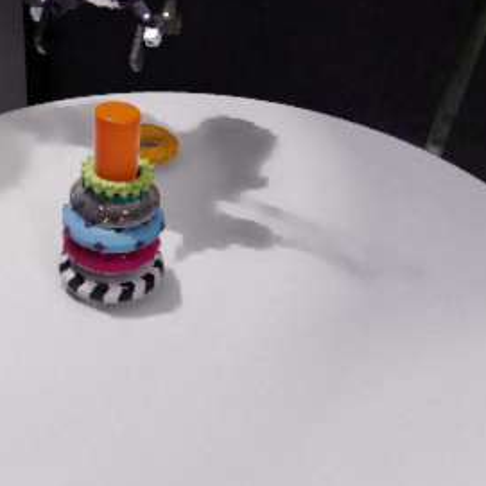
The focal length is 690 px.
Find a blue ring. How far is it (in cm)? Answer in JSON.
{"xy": [70, 219], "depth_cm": 64.9}
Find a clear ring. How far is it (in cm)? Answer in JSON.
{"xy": [119, 216], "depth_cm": 63.1}
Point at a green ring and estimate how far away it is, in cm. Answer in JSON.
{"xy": [88, 178], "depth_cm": 62.2}
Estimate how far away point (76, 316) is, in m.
0.666
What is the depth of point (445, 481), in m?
0.601
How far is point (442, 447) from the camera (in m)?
0.630
